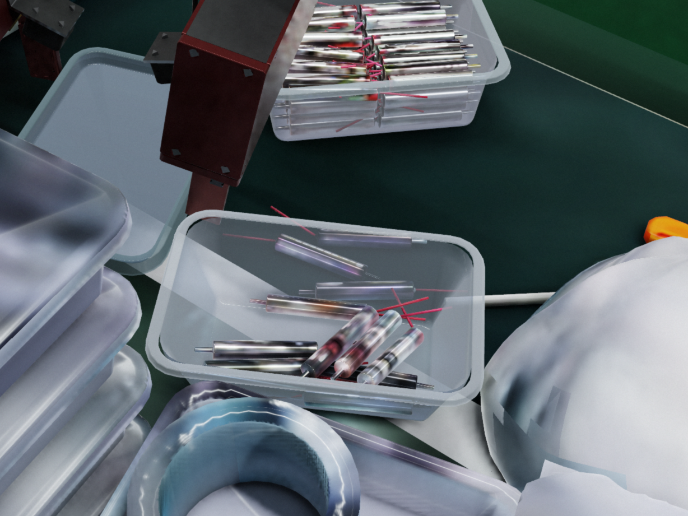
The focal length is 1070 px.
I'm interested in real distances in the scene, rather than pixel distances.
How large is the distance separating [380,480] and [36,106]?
0.409 m

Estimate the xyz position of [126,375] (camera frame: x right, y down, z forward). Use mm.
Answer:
(-99, 53, 485)

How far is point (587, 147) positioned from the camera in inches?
30.02

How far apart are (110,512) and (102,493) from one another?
44 mm

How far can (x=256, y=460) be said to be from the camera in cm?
49.2

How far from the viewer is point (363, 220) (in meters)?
0.702

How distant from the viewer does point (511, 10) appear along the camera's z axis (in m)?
2.121

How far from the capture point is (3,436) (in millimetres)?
399

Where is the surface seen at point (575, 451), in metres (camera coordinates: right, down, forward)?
(0.109, 0.092, 0.503)

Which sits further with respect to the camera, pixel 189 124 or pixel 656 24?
pixel 656 24

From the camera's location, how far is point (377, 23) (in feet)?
2.541

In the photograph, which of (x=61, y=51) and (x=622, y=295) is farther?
(x=61, y=51)

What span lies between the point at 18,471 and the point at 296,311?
0.756ft

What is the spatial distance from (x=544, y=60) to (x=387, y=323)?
1499 mm

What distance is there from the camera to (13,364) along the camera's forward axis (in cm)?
39.9

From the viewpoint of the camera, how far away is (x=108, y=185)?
0.415m

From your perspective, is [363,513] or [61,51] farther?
[61,51]
